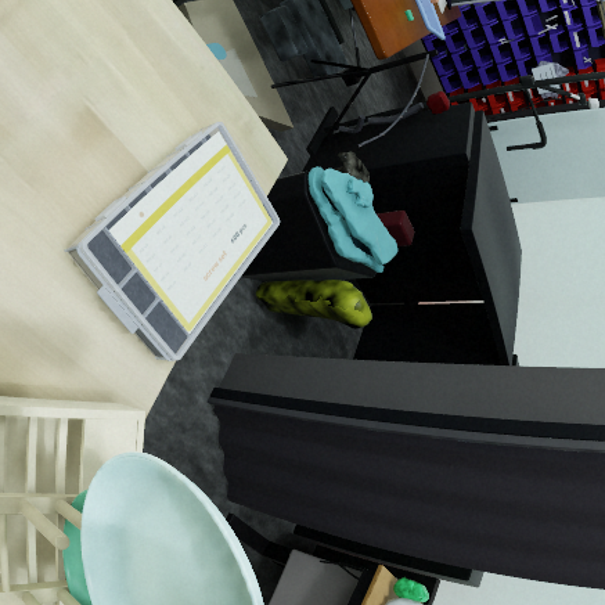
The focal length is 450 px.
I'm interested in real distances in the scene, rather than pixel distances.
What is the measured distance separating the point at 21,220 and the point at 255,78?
5.422 ft

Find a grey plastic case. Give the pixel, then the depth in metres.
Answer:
(140, 259), 0.333 metres

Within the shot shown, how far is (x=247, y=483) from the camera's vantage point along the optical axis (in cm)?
149.8

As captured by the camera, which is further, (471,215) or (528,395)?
(471,215)

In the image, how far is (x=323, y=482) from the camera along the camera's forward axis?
51.51 inches

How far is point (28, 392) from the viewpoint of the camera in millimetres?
283

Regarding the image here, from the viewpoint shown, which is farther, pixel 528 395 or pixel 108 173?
pixel 528 395

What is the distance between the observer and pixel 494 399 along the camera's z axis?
104.9cm

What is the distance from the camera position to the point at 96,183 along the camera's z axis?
335mm

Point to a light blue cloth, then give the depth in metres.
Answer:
(370, 236), 1.421 metres

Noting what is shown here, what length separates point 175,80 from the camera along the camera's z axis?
1.323 ft

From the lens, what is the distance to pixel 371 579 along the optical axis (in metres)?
1.169

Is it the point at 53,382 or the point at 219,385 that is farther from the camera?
the point at 219,385

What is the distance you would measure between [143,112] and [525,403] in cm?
102.2

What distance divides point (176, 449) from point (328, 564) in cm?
67.3

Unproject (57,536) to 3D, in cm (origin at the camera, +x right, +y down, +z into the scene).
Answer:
(-12.6, 12.2, 18.9)

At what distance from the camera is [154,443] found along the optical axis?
1.340m

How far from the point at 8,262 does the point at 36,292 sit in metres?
0.032

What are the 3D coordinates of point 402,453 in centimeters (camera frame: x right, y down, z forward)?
(27.0, 39.7, 113.7)

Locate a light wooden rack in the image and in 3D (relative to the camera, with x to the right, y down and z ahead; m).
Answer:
[29,593], at (-0.177, 0.193, 0.216)
